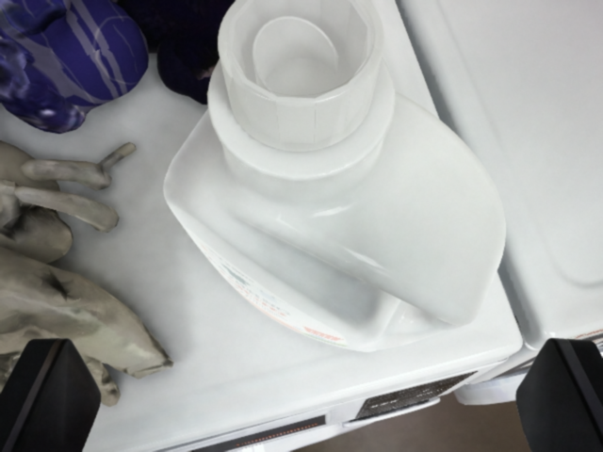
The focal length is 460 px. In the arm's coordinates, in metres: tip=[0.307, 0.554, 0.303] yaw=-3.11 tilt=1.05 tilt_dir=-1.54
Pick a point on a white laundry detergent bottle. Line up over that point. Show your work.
White laundry detergent bottle: at (421, 201)
Where the gripper would land: (303, 353)
Offset right in the image ≈ 0.043 m
Offset up in the image ≈ 0.047 m
Image right, in the arm's axes = (cos(yaw), sin(yaw)) = (cos(-3.11), sin(-3.11)) = (-1.000, -0.032)
Image up, in the arm's axes = (-sin(yaw), cos(yaw)) = (0.032, -1.000)
Move = offset right × image right + offset up × image up = 0.043 × (-1.000, -0.032) + 0.047 × (0.032, -1.000) = (-0.041, -0.048) m
Goal = tip + move = (0.307, 0.554) + (-0.041, -0.048) = (0.266, 0.506) m
Length of the move = √((-0.041)² + (-0.048)²) = 0.063 m
Lined up before the move (within 0.02 m)? 0.063 ≥ 0.02, so no
